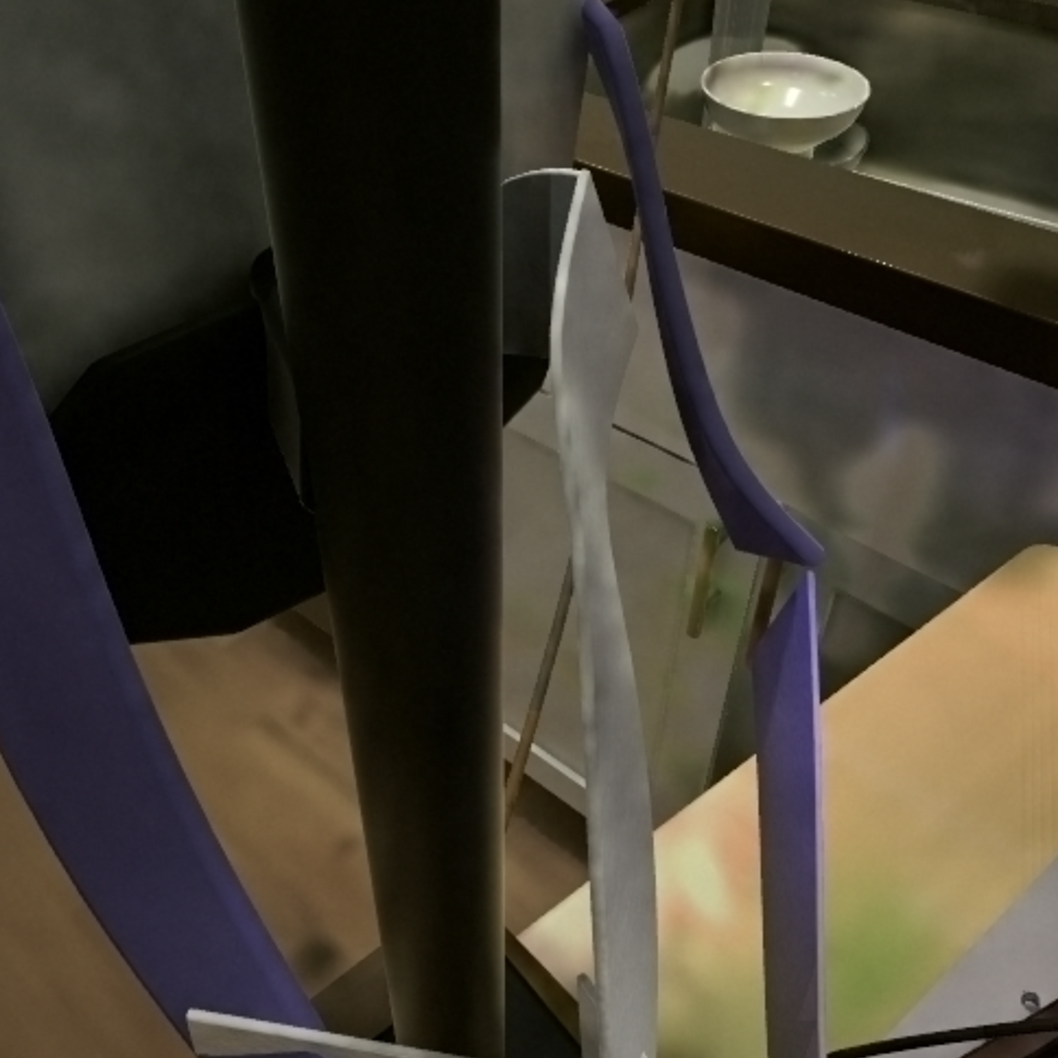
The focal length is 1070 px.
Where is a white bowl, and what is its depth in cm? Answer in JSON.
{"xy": [759, 110], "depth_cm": 105.4}
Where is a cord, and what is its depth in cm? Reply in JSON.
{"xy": [991, 1032], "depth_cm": 24.1}
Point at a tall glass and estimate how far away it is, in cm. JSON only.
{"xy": [742, 9], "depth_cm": 105.3}
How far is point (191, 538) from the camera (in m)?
0.178
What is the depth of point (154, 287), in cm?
16.4
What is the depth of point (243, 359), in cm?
16.9
